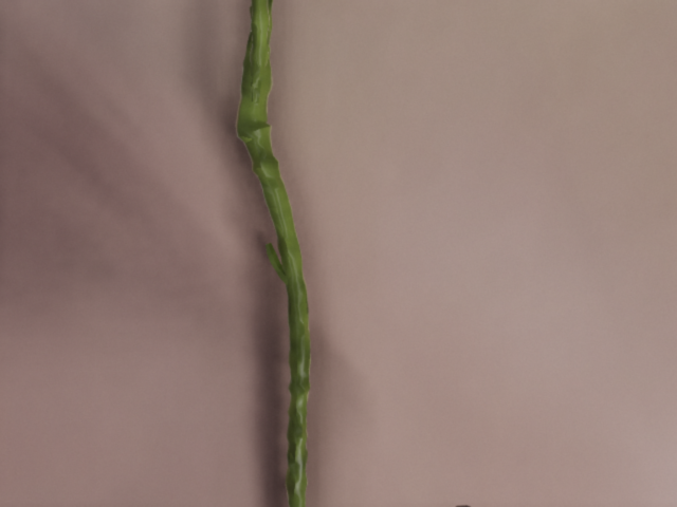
### What's the camera's distance to point (x=363, y=340)?
0.135 meters

### In this image, is point (x=601, y=323) over 0.32 meters away from the camera?
Nope

### How far is point (x=449, y=155) from where the picture was taken?
0.129 meters

### i need the depth for point (x=154, y=365)
0.134 meters

### is point (x=185, y=60) closer than 0.3 meters to the camera
Yep

### distance from camera to point (x=25, y=452)?
0.136 meters

### Does the gap between the lens and point (x=143, y=367) exceed 0.09 meters?
Yep

### Can you measure point (x=25, y=452) to point (x=363, y=340)?
0.095 meters

